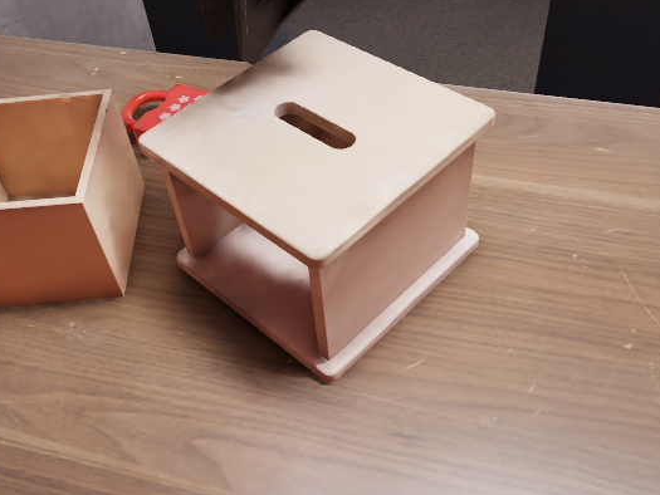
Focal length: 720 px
[request] The wooden box at (335, 219) — depth? Give it in cm. Answer in a sentence.
[reply] The estimated depth of the wooden box at (335, 219) from the camera is 36.2 cm.
[request] I'd like the distance from the camera to the wooden drawer at (13, 210). Give it in cm. Answer in a sentence.
[reply] In camera coordinates, the wooden drawer at (13, 210) has a depth of 41.8 cm.
[request] Is the spot at (255, 416) farther from the camera than the spot at (60, 72), or is it the other way around? Answer in a sentence.
[reply] Of the pair the spot at (255, 416) and the spot at (60, 72), the one farther out is the spot at (60, 72).
[request] Guess how far the spot at (264, 476) is from the lens. Give it in cm. Answer in a sentence.
[reply] From where the picture was taken, the spot at (264, 476) is about 38.9 cm away.
[request] Find the depth of the spot at (98, 270). Give it in cm. Answer in a sentence.
[reply] As far as I can tell, the spot at (98, 270) is 46.0 cm from the camera.
[request] how far away is the spot at (64, 352) from the camera in this shot
Give it in cm. Answer in a sentence.
[reply] The spot at (64, 352) lies at roughly 45.3 cm from the camera.
[request] What's the z-distance of the spot at (265, 160) from the camera? Give it in cm. Answer in a sentence.
[reply] From the lens, the spot at (265, 160) is about 39.6 cm away.
[request] Where along the depth axis is the spot at (259, 84), counting from the camera? Give it in cm. Answer in a sentence.
[reply] From where the picture was taken, the spot at (259, 84) is about 44.5 cm away.
